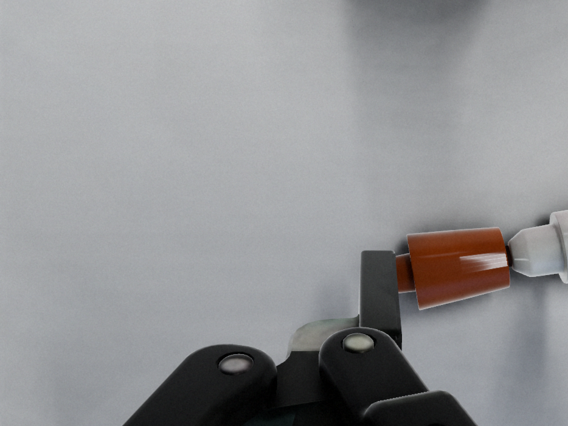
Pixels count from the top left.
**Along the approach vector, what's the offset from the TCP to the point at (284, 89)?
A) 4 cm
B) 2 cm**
A) 4 cm

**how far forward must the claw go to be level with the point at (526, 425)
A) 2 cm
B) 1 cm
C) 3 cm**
C) 3 cm

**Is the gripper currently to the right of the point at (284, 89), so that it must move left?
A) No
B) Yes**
B) Yes

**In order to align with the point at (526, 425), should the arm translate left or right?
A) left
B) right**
B) right

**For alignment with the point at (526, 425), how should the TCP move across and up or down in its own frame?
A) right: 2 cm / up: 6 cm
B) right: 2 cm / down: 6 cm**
B) right: 2 cm / down: 6 cm

